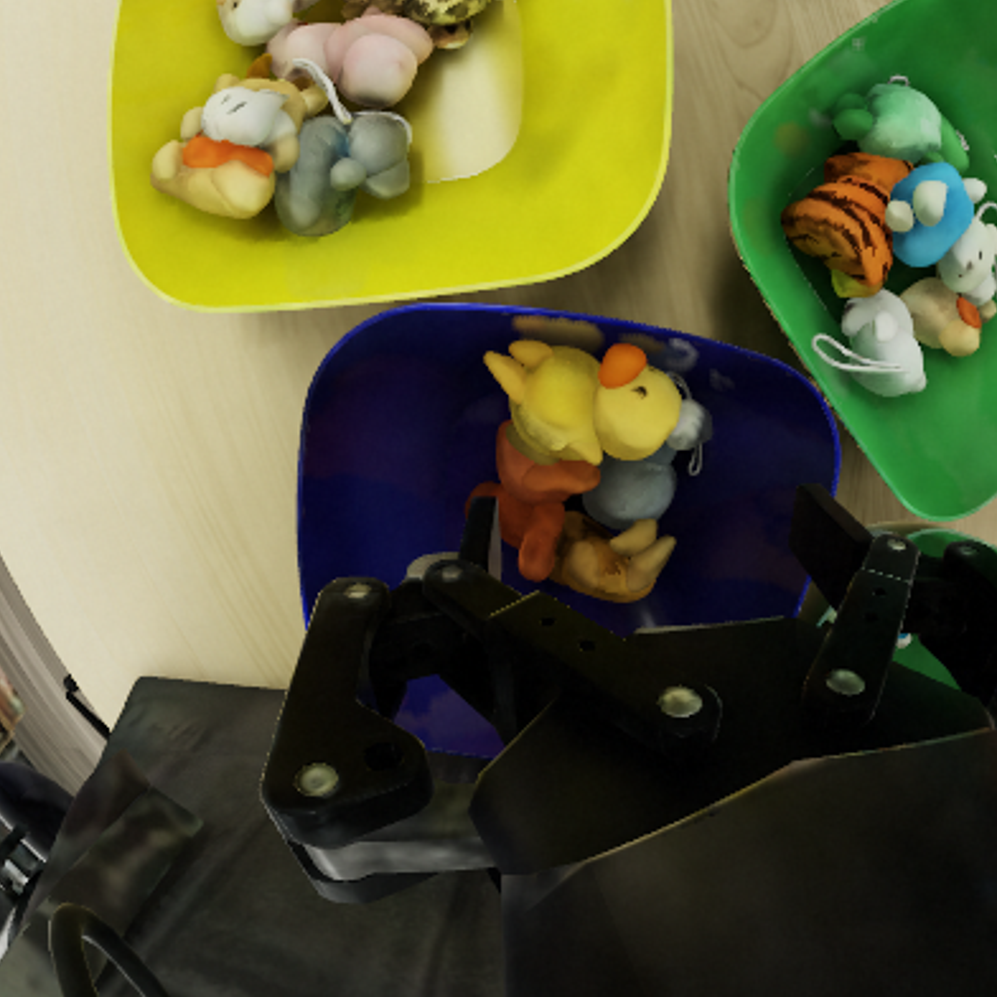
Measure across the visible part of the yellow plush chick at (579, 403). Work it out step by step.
Actual size ≈ 7.8 cm
Endpoints: (509, 399), (709, 412)
Size in pixels = √((709 - 509)² + (412 - 399)²) = 200 px
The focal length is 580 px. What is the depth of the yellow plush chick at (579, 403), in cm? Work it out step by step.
Depth = focal length · actual size / size in pixels = 580 · 7.8 / 200 = 22.6 cm
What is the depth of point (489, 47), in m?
0.210
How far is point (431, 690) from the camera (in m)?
0.258
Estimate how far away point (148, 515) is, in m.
0.277
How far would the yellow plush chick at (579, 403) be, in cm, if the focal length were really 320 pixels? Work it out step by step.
Depth = focal length · actual size / size in pixels = 320 · 7.8 / 200 = 12.5 cm
